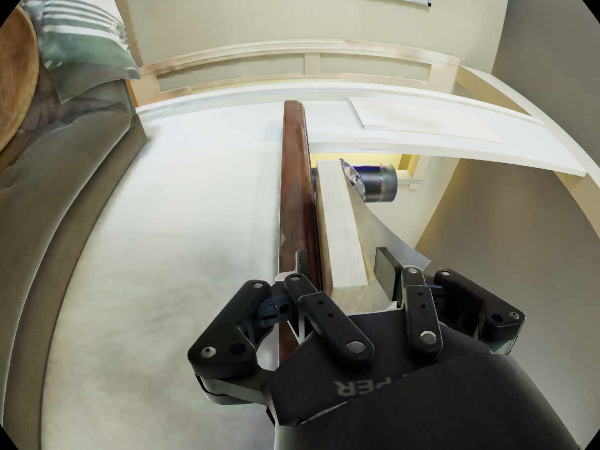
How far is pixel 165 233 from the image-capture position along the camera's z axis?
325 millimetres

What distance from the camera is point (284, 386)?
0.205ft

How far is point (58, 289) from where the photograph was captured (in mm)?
233

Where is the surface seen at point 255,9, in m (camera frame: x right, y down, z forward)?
(-0.238, -1.151, 0.965)

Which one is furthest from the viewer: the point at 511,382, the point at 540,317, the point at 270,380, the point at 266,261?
the point at 540,317

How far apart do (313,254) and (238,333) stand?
137 millimetres

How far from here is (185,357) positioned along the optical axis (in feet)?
0.715

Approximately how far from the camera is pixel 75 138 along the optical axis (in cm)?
25.2

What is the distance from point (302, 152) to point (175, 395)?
1.050 feet

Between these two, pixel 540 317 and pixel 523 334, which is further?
pixel 523 334

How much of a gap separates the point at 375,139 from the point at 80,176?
52.6cm

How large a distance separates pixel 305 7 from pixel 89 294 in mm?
1483

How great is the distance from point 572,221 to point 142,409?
1658 mm

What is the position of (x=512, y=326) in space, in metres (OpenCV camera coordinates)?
(0.086, 0.041, 0.069)

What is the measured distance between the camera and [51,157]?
21.5 centimetres

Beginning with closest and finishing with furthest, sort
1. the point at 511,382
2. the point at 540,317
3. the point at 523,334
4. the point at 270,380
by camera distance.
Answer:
1. the point at 511,382
2. the point at 270,380
3. the point at 540,317
4. the point at 523,334

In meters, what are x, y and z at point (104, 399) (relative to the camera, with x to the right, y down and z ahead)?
(-0.226, 0.200, 0.172)

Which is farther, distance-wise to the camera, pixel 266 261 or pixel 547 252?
pixel 547 252

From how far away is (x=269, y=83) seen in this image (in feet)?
4.309

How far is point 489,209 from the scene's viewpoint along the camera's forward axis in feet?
4.748

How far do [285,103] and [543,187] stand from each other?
149.3 centimetres

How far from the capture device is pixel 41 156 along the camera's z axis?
20.8cm

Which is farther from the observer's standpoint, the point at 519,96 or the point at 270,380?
the point at 519,96
